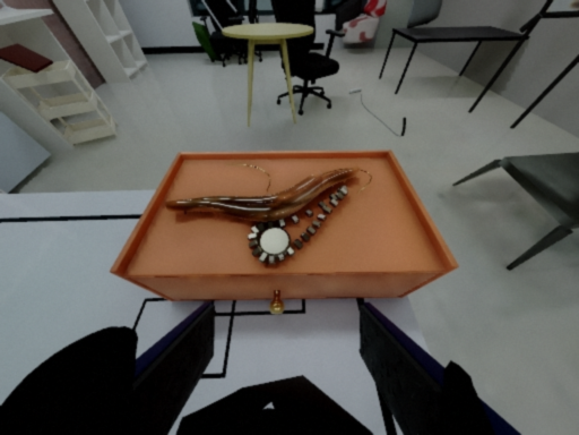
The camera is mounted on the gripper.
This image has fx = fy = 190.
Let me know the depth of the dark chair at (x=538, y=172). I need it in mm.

The dark chair at (x=538, y=172) sits 922 millimeters from the camera.

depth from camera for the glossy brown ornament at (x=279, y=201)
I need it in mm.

The camera's distance to the glossy brown ornament at (x=279, y=201) comes out to 155 millimeters.

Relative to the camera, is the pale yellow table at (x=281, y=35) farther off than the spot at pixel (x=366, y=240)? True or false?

true

